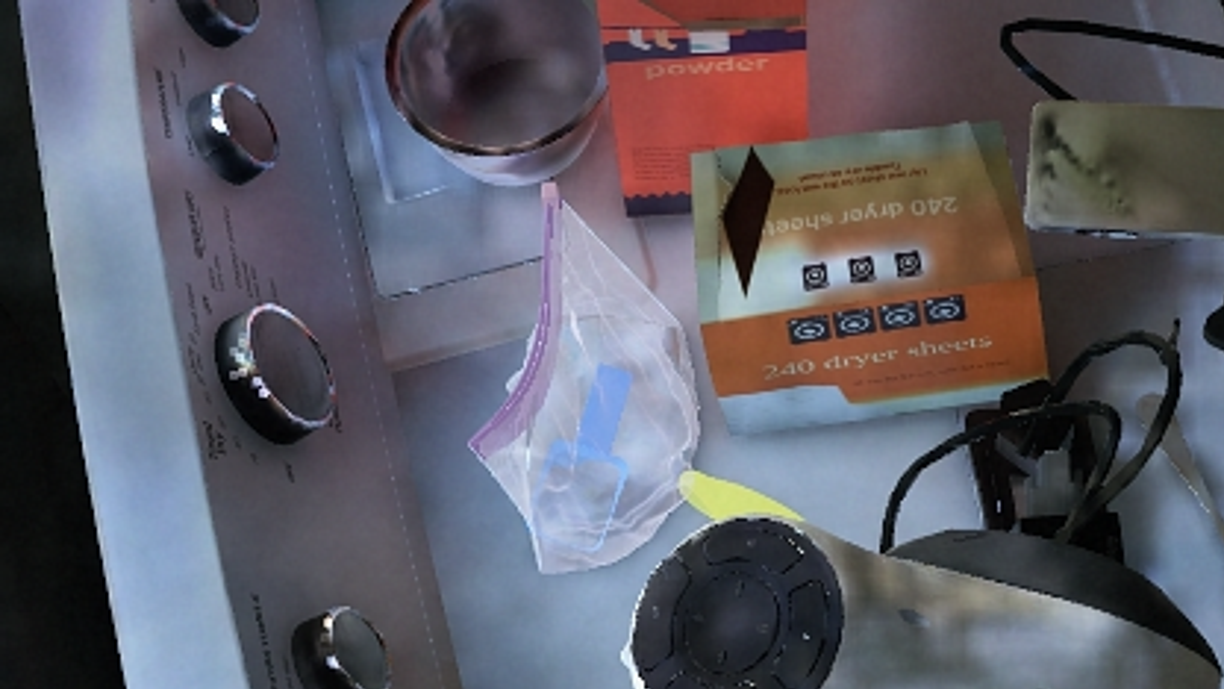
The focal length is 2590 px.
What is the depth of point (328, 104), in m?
1.482
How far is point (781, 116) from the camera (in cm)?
135.6
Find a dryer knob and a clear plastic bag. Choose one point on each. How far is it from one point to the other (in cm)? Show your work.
Dryer knob: pixel (286, 384), depth ≈ 128.0 cm
Clear plastic bag: pixel (557, 457), depth ≈ 127.6 cm
Difference across the image ≈ 13.9 cm
Depth difference = 128.0 − 127.6 = 0.4 cm
Straight-line distance = √(difference across the image² + depth difference²) = √(13.9² + 0.4²) = 13.9 cm
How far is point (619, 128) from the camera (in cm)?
135.7
